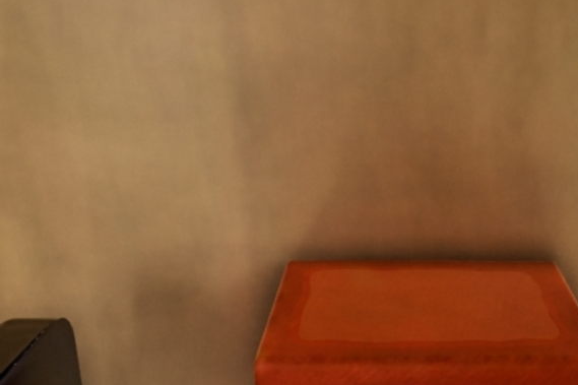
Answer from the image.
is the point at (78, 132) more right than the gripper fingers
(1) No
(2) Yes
(1) No

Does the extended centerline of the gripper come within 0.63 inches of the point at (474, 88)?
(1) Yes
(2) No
(2) No

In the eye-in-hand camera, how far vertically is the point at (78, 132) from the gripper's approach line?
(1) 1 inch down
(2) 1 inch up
(2) 1 inch up

